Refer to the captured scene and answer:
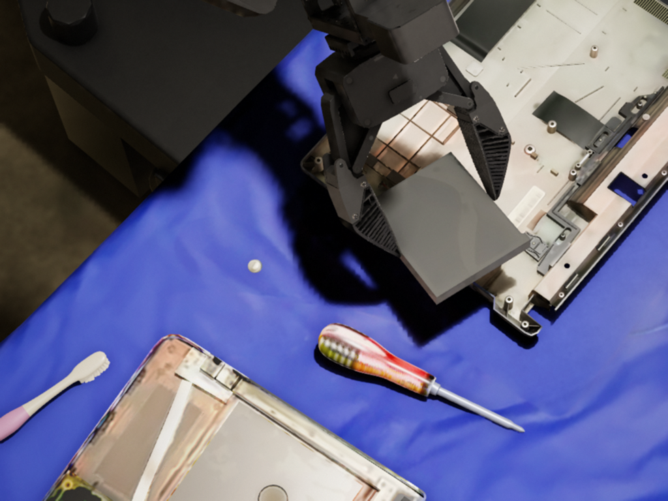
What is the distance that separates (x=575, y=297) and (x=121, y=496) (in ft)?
1.278

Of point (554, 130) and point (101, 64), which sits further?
point (101, 64)

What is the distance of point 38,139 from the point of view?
233.3cm

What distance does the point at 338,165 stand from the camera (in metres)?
1.320

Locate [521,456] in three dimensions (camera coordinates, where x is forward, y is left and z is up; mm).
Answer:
(1373, -144, -159)

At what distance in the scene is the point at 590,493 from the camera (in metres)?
1.359

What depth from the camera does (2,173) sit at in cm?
231.5

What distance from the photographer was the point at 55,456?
4.556 feet

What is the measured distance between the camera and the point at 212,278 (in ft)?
4.737

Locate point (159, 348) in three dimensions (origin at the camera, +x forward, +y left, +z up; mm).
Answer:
(1412, 138, -78)

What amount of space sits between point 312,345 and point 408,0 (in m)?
0.322

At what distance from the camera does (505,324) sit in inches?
55.81

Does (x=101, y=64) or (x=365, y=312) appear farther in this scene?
(x=101, y=64)

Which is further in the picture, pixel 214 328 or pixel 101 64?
pixel 101 64

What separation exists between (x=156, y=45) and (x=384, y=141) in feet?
2.115

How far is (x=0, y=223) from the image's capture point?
7.503ft

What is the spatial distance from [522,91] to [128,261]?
0.356m

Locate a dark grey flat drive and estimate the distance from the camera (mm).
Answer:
(425, 221), 1381 mm
